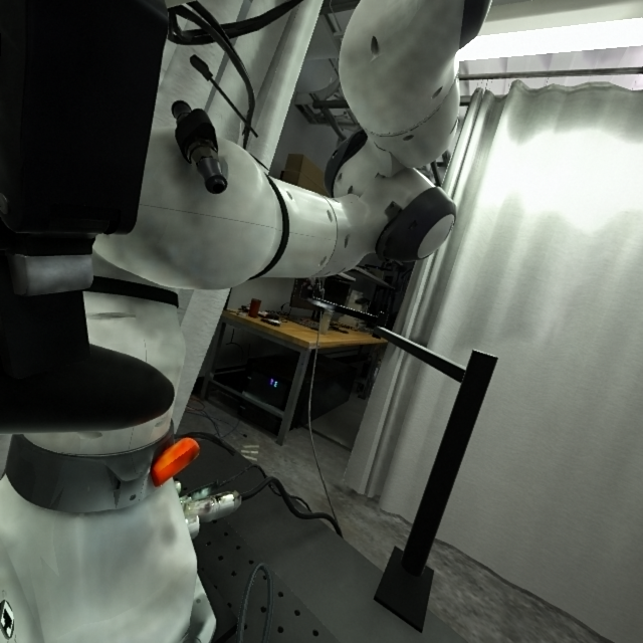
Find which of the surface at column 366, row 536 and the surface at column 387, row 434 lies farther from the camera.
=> the surface at column 387, row 434
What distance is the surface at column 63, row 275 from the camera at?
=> approximately 9.1 centimetres
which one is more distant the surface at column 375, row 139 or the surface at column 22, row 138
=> the surface at column 375, row 139
